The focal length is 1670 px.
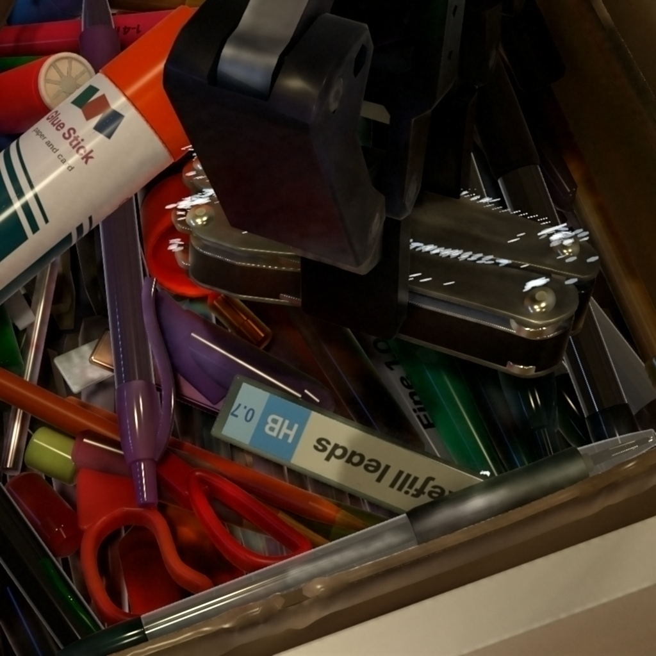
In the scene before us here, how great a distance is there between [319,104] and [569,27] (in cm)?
15.7

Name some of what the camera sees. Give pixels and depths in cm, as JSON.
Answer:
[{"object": "glue stick", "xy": [88, 138], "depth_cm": 37.7}, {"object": "multitool", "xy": [534, 288], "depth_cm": 34.5}, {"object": "purple pen", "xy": [127, 327], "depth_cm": 38.9}]

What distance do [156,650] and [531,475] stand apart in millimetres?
88

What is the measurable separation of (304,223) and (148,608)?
4.80 inches

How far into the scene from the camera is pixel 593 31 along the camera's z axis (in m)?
0.378

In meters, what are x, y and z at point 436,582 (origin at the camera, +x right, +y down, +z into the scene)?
(0.022, 0.052, 0.342)

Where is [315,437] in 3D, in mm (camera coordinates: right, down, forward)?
(-3, 25, 382)

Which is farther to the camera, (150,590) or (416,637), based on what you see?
(150,590)

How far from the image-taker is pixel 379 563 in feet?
1.047

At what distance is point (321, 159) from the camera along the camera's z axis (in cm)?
26.5

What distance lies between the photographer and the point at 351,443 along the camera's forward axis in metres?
0.381

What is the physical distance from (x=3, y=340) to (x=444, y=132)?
12.1 centimetres

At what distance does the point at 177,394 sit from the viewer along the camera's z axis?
1.305 feet

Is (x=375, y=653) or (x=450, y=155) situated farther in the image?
(x=450, y=155)

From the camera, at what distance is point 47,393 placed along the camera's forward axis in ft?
1.280

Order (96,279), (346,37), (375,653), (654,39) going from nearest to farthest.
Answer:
1. (346,37)
2. (375,653)
3. (654,39)
4. (96,279)

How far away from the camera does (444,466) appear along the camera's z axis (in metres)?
0.378

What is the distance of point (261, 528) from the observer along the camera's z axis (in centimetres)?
37.1
